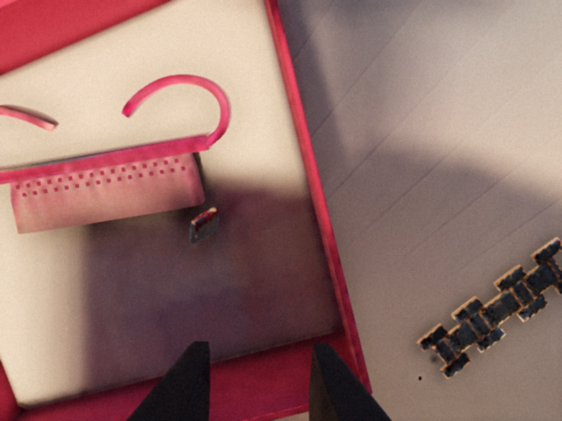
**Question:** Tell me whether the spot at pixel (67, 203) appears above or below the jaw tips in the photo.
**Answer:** Above

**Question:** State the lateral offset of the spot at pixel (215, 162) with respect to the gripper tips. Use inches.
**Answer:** Left: 0.5 in

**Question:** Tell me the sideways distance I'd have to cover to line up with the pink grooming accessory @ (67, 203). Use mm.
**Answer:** Left: 49 mm

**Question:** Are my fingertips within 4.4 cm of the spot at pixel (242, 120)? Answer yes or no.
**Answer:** No

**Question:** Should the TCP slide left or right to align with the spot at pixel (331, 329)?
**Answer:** Right

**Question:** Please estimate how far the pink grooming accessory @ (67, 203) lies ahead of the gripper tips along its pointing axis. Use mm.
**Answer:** 49 mm

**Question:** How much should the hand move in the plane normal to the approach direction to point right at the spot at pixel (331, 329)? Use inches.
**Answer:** Right: 0.7 in, then down: 1.1 in

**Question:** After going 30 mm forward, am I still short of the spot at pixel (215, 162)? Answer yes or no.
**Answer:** Yes

